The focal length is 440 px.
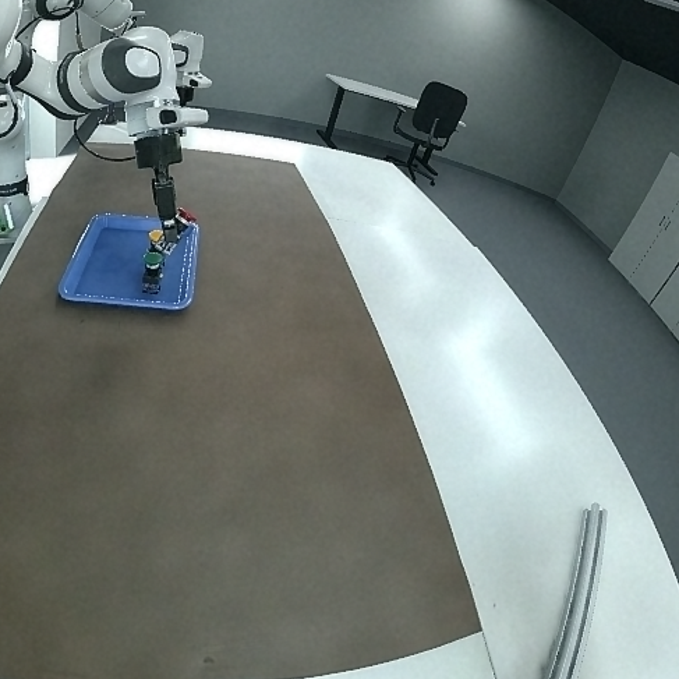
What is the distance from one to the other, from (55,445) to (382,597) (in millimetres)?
506

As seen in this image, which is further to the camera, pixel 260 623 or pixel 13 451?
pixel 13 451

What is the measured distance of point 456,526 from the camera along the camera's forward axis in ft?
2.119

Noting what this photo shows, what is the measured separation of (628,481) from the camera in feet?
2.892

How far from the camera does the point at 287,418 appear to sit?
69.0 centimetres

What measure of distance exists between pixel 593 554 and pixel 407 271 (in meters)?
0.843

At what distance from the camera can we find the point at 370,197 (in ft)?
5.138

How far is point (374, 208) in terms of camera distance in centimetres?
148.7

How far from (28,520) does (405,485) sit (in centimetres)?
55.7

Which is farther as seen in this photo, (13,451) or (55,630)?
(13,451)

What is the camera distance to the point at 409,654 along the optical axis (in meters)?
0.467

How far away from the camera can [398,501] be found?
642mm

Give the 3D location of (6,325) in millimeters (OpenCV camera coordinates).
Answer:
(-588, -34, 615)

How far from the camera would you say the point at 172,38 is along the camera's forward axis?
0.998 m

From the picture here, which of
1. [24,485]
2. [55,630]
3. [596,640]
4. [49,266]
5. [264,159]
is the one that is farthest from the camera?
[264,159]

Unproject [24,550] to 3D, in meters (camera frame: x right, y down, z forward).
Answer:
(-0.377, 0.259, 0.387)

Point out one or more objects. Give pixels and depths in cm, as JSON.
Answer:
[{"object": "aluminium bar", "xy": [572, 650], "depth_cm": 48.9}]

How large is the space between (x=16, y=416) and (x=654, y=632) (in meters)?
1.240
